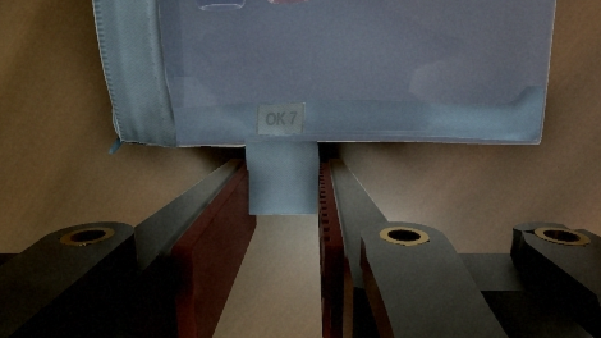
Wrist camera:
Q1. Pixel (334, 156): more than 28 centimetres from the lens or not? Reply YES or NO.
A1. NO

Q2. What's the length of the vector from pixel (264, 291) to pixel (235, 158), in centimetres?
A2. Roughly 4.9 centimetres.

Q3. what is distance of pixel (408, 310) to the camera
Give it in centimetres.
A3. It's 3.3 centimetres away.

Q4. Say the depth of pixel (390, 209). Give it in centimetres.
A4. Close to 13.7 centimetres.

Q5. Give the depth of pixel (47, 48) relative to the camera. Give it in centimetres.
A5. About 13.0 centimetres from the camera.

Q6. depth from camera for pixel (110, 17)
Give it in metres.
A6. 0.101 metres.

